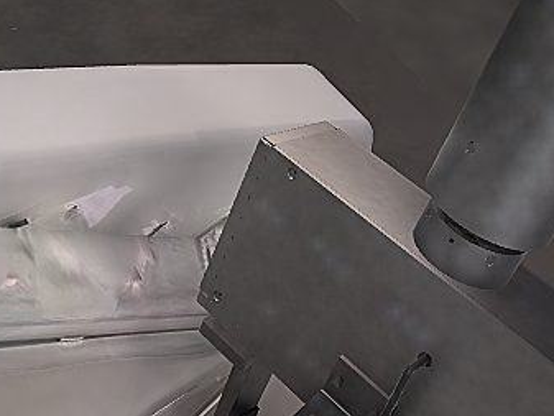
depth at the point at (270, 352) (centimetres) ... 34.8
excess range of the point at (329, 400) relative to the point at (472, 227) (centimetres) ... 5.1
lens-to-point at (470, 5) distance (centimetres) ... 192.7
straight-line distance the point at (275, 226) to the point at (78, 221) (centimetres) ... 15.6
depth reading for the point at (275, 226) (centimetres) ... 33.2
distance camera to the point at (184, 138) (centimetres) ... 46.4
